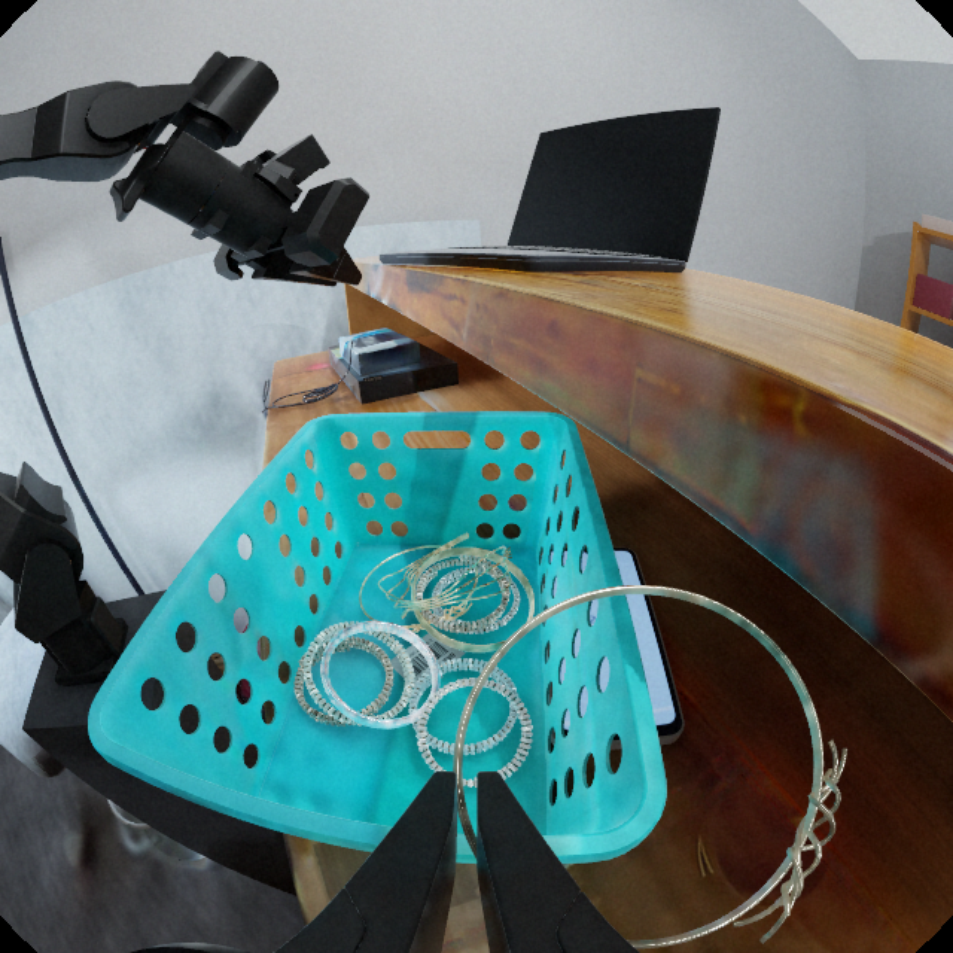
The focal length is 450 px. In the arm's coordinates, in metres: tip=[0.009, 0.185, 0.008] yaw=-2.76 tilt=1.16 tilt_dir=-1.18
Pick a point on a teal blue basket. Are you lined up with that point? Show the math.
Teal blue basket: pixel (326, 786)
Where the gripper would land if lowered straight down: (471, 835)
Error right in the picture ≈ -0.085 m
Error up in the picture ≈ 0.049 m
Picture right, in the arm's axes = (cos(yaw), sin(yaw)) = (cos(-2.76), sin(-2.76)) = (-0.928, -0.372)
Picture up, in the arm's axes = (-sin(yaw), cos(yaw)) = (0.372, -0.928)
Move = error right × picture right + error up × picture up = -0.085 × (-0.928, -0.372) + 0.049 × (0.372, -0.928) = (0.097, -0.014) m
New position = tip + move = (0.009, 0.185) + (0.097, -0.014) = (0.106, 0.171) m
Length of the move = √(0.097² + (-0.014)²) = 0.098 m
Lined up (within 0.02 m)? 0.098 ≥ 0.02, so no
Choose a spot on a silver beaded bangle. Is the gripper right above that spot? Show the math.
Silver beaded bangle: pixel (308, 660)
Where the gripper would land if lowered straight down: (471, 835)
Error right in the picture ≈ -0.098 m
Error up in the picture ≈ 0.114 m
Picture right, in the arm's axes = (cos(yaw), sin(yaw)) = (cos(-2.76), sin(-2.76)) = (-0.928, -0.372)
Picture up, in the arm's axes = (-sin(yaw), cos(yaw)) = (0.372, -0.928)
Move = error right × picture right + error up × picture up = -0.098 × (-0.928, -0.372) + 0.114 × (0.372, -0.928) = (0.133, -0.069) m
New position = tip + move = (0.009, 0.185) + (0.133, -0.069) = (0.142, 0.116) m
Length of the move = √(0.133² + (-0.069)²) = 0.150 m
Lined up (within 0.02 m)? 0.150 ≥ 0.02, so no
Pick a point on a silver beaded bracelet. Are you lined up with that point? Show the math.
Silver beaded bracelet: pixel (527, 733)
Where the gripper would land if lowered straight down: (471, 835)
Error right in the picture ≈ 0.026 m
Error up in the picture ≈ 0.080 m
Picture right, in the arm's axes = (cos(yaw), sin(yaw)) = (cos(-2.76), sin(-2.76)) = (-0.928, -0.372)
Picture up, in the arm's axes = (-sin(yaw), cos(yaw)) = (0.372, -0.928)
Move = error right × picture right + error up × picture up = 0.026 × (-0.928, -0.372) + 0.080 × (0.372, -0.928) = (0.006, -0.084) m
New position = tip + move = (0.009, 0.185) + (0.006, -0.084) = (0.015, 0.101) m
Length of the move = √(0.006² + (-0.084)²) = 0.084 m
Lined up (within 0.02 m)? 0.084 ≥ 0.02, so no
